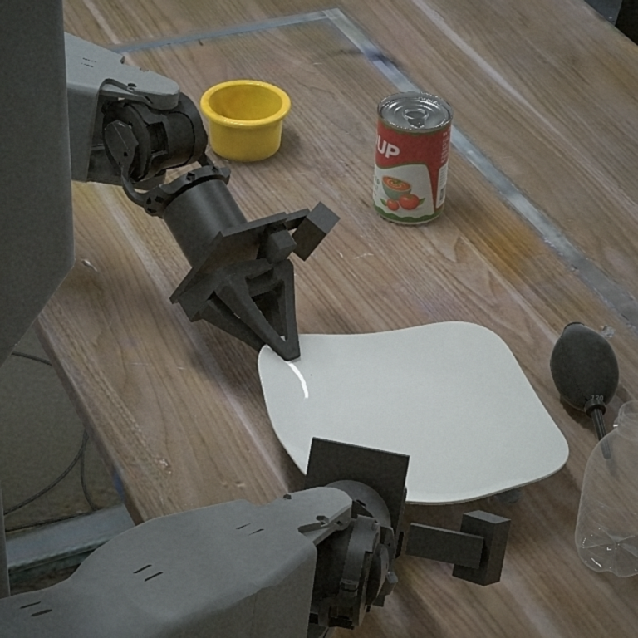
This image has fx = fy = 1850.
For the point at 45,210 and the point at 459,350, which is farther from the camera? Answer: point at 459,350
Of the point at 63,576 and the black air blower @ 591,381, which has the smaller depth? Answer: black air blower @ 591,381
Depth reading at the white plate @ 480,387? Measure in feet. Number only. Answer: 5
is the point at 139,547 closer than 1 ft to the camera
(Y/N) Answer: N
Am I right that the point at 390,164 is closer to the camera than the point at 448,570, or not? (Y/N) Answer: N
Tell me the distance between the camera and the point at 468,489. Measure in feet. Number only. Answer: 4
